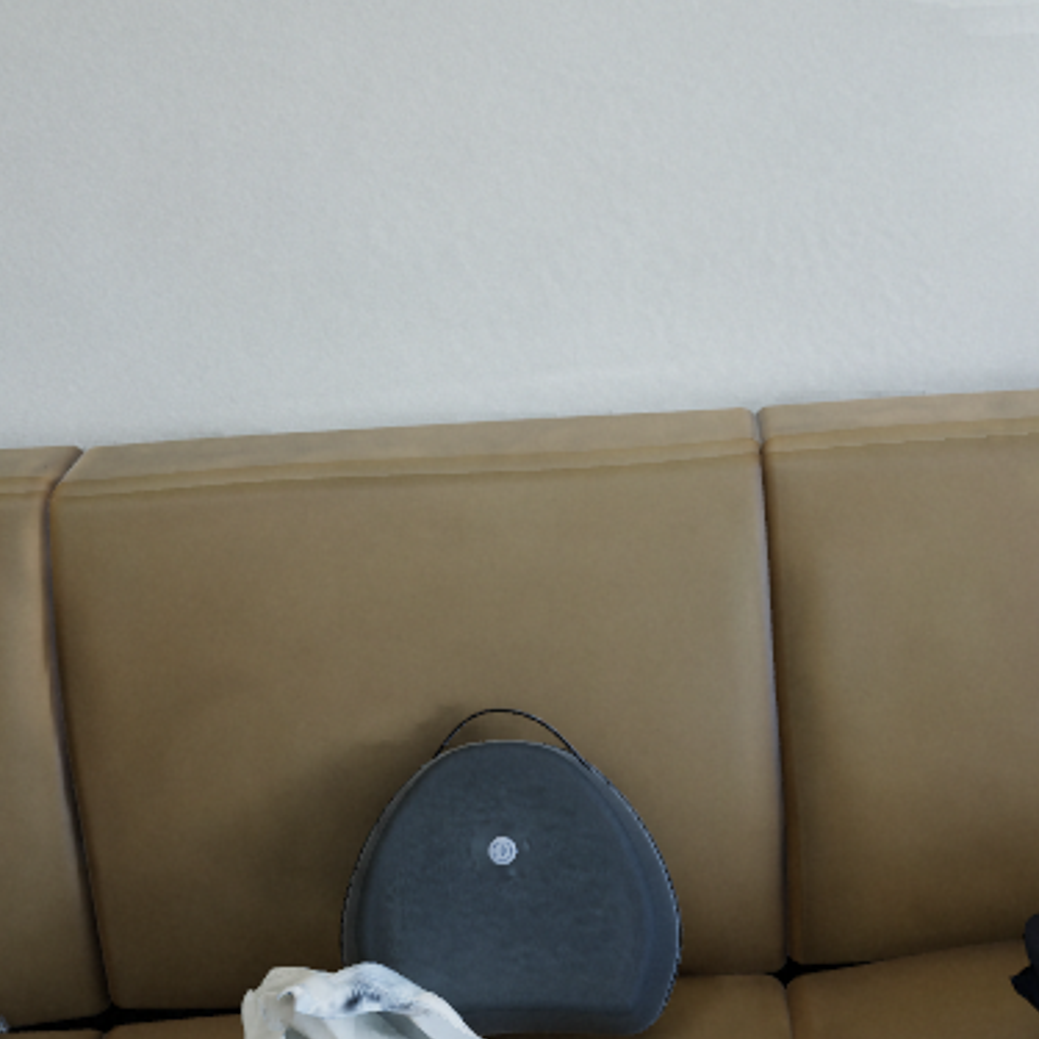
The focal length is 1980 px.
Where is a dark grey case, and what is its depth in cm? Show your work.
Location: (538, 840)
Endpoints: (382, 814), (678, 961)
Apparent span = sqrt((678 - 382)^2 + (961 - 814)^2) = 330 px
Physical span: about 26.3 cm
Depth = focal length * physical span / apparent span = 1980 * 26.3 / 330 = 157.8 cm
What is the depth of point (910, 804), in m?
1.63
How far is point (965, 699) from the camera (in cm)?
160.7
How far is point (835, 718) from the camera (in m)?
1.62
